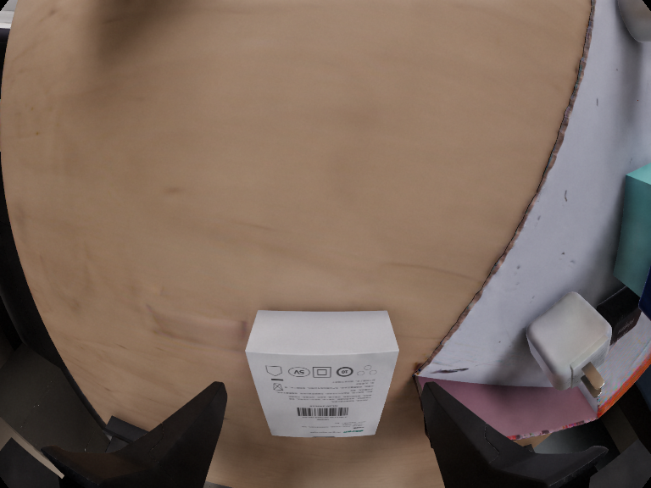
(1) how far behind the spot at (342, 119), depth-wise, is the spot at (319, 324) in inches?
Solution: It's 1.0 in deeper.
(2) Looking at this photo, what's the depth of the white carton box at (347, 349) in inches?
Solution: Maybe 3.9 in.
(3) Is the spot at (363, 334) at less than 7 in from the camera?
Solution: yes
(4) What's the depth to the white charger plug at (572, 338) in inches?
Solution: Somewhere near 3.7 in.
